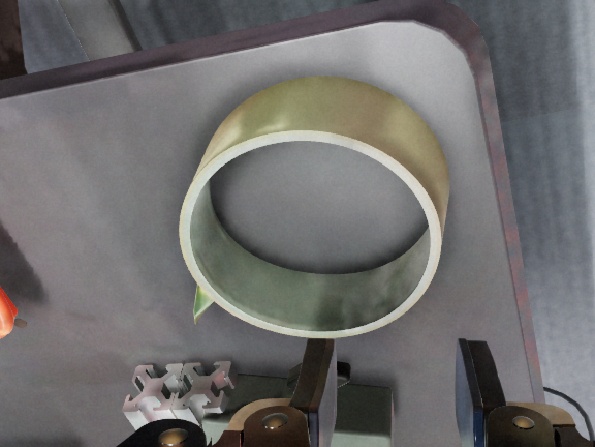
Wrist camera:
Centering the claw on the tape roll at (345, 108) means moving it one centimetre left and six centimetres up.
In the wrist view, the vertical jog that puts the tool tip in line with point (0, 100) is six centimetres up.
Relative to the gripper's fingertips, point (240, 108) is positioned five centimetres left, six centimetres up and six centimetres forward.
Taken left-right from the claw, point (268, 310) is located four centimetres left.
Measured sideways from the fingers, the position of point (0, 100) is twelve centimetres left.
